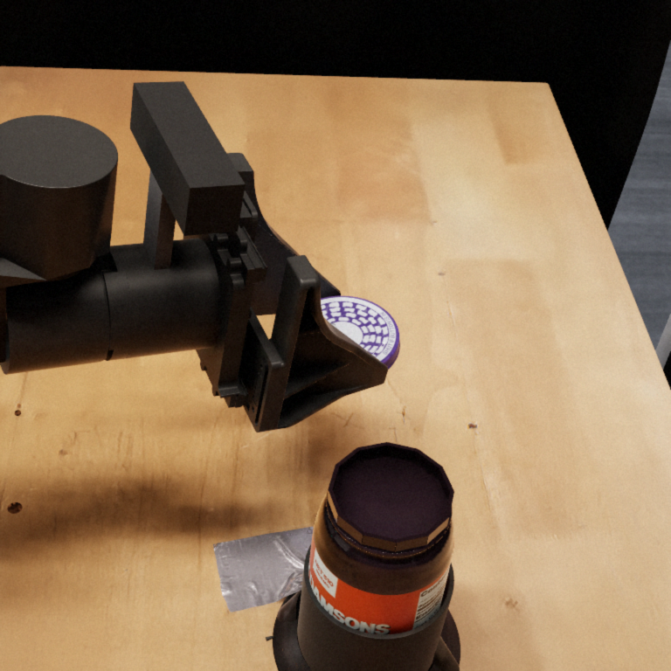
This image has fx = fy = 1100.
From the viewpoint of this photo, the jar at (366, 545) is 51.2cm away.
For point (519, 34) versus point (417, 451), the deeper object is point (519, 34).
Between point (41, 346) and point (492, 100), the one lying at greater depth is point (492, 100).
